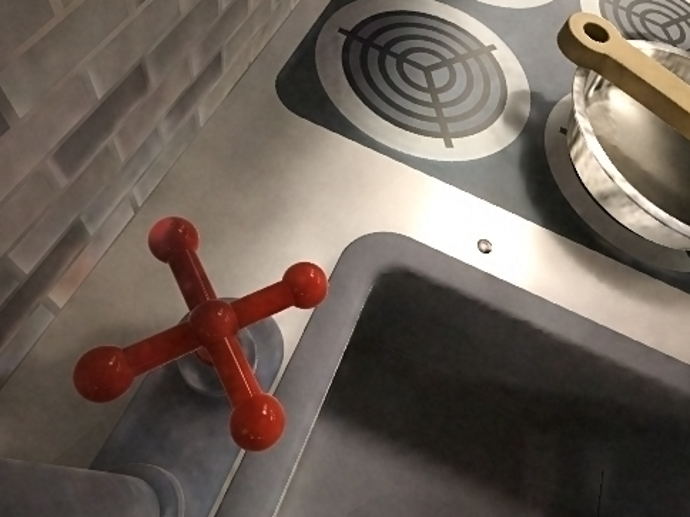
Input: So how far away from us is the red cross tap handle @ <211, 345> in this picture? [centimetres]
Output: 10.8 centimeters
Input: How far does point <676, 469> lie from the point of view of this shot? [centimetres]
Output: 20.3 centimeters
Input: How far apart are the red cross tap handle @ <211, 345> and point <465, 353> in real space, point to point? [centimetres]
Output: 14.9 centimeters
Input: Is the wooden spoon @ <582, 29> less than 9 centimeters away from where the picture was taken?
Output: no
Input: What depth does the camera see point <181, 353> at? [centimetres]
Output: 10.8 centimeters
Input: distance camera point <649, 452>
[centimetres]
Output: 22.0 centimeters
